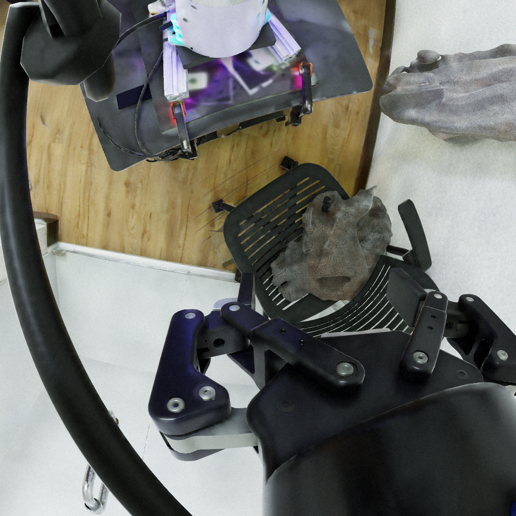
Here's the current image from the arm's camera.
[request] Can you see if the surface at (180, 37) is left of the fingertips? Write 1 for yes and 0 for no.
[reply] 1
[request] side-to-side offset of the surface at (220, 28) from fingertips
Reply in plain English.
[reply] Estimate: 98 mm left.
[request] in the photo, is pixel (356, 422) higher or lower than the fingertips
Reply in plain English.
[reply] In the photo, pixel (356, 422) appears lower than the fingertips.
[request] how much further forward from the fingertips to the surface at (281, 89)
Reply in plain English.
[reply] Something like 372 mm.
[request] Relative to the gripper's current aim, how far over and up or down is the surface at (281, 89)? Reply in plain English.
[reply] That's 2 mm left and 215 mm up.
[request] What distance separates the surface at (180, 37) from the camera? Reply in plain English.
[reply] Around 306 mm.
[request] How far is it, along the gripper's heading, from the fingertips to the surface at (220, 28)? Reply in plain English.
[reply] I'd say 219 mm.
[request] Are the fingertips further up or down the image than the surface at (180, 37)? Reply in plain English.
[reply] The fingertips are further down in the image.
